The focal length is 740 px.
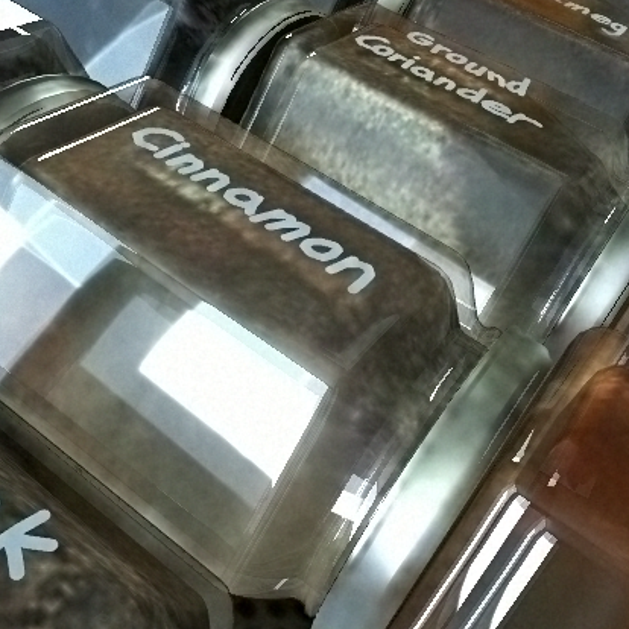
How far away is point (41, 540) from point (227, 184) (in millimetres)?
68

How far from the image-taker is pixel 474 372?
110 mm

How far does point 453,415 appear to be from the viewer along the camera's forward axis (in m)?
0.106

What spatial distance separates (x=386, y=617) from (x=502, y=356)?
42 millimetres

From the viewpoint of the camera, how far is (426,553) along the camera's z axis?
0.103m

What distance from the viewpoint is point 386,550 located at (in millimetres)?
104

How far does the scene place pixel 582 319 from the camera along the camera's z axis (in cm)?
15.6

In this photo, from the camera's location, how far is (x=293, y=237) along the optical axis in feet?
0.395

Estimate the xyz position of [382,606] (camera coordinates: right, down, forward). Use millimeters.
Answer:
(10, 41, 106)

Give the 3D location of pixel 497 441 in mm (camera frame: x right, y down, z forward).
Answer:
(26, 18, 106)

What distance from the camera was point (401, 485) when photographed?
10.3cm

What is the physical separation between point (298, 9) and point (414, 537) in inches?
5.56

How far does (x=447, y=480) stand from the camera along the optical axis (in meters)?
0.103

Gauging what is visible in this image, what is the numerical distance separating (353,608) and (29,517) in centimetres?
5.1

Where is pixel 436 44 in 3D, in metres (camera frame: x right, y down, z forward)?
(0.031, -0.068, 0.185)

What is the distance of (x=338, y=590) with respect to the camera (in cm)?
10.8

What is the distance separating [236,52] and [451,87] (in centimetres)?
5.4

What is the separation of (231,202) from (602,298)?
8.1 centimetres
